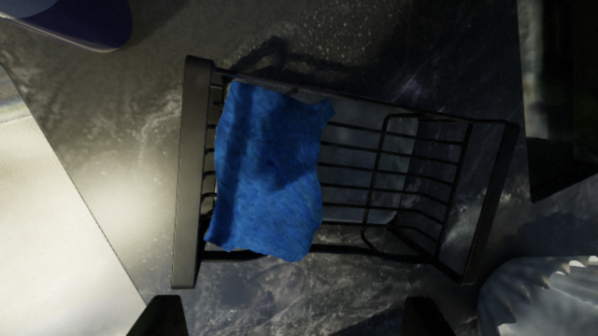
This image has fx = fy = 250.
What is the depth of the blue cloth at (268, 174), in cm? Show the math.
Real span ≈ 9.9 cm
Endpoints: (259, 252), (279, 92)
Span in the image = √((279 - 259)² + (252 - 92)²) = 161 px
Distance from the camera = focal length × real span / span in the image = 250 × 9.9 / 161 = 15.4 cm
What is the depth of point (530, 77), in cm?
40.4
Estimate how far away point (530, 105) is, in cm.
41.8
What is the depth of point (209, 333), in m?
0.228
